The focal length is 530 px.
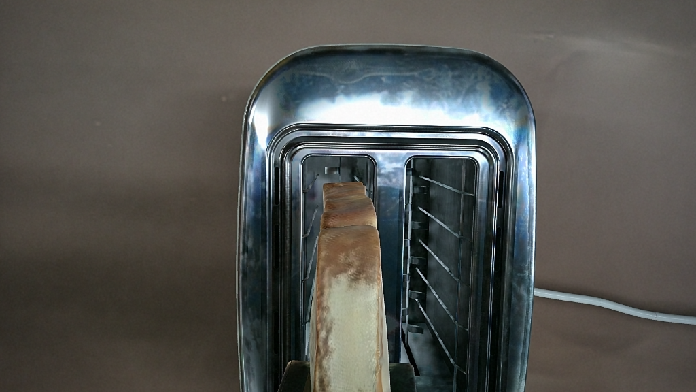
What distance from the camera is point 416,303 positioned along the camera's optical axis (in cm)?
42.8

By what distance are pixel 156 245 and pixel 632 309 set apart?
418 millimetres

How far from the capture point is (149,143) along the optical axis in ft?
1.44

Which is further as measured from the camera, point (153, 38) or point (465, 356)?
point (153, 38)

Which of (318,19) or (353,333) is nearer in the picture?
(353,333)

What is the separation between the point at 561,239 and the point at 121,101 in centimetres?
39.3

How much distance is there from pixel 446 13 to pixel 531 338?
0.29m

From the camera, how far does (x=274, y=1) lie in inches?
16.91

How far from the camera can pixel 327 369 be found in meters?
0.12

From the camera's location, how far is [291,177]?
264 millimetres

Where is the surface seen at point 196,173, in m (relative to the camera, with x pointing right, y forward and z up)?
(-0.127, 0.443, 0.019)

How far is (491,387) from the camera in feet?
0.92

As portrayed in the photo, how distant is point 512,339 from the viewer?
0.28 meters

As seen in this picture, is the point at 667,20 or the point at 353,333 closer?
the point at 353,333

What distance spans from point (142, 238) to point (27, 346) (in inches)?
5.47

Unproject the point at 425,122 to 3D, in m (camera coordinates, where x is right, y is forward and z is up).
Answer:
(0.039, 0.261, 0.037)

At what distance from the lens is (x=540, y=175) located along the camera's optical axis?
453 millimetres
